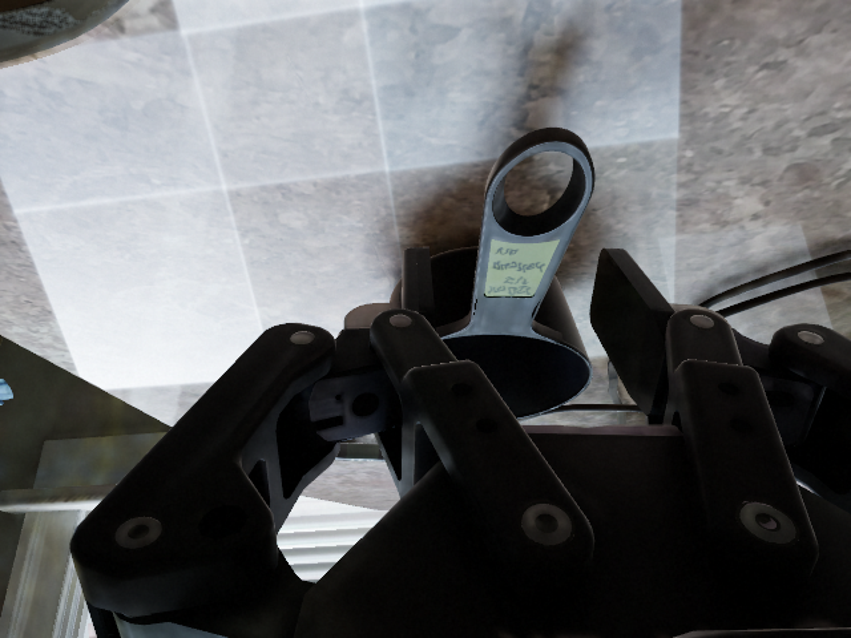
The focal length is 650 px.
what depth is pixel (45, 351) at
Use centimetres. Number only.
30.8
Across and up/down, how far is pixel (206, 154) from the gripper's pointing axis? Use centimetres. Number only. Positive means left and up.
8.2, 2.6
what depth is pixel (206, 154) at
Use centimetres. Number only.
18.4
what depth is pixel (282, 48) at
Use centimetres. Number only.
15.1
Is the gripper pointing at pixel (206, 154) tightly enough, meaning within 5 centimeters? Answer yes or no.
No.
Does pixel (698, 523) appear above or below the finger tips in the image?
Below.
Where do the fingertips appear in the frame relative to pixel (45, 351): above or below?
Above.
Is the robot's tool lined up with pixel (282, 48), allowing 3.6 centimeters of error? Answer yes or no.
No.
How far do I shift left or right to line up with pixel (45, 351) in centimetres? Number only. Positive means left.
19.6
